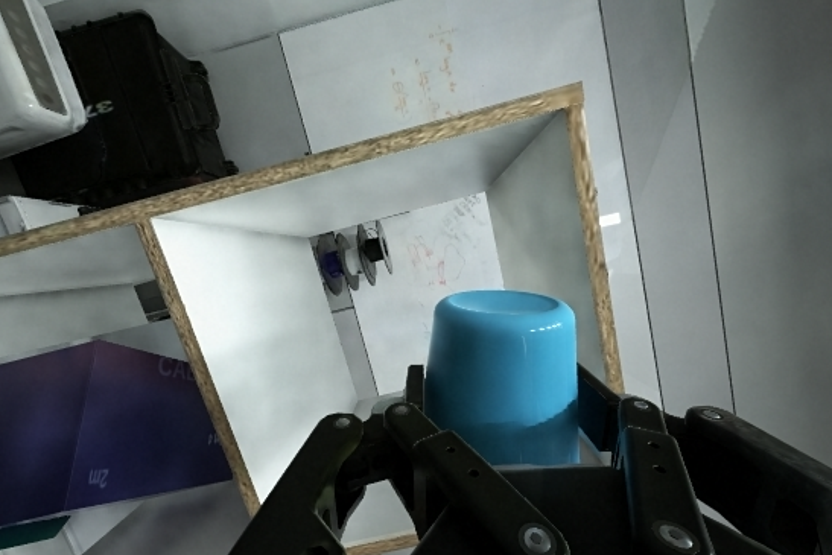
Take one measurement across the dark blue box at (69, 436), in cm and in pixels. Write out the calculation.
Real size ≈ 14.4 cm
Edge pixels: (48, 351), (88, 510)
Size in the image = √((88 − 48)² + (510 − 351)²) = 164 px
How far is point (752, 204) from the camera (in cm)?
129.6
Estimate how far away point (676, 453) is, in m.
0.078
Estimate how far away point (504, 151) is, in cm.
28.0
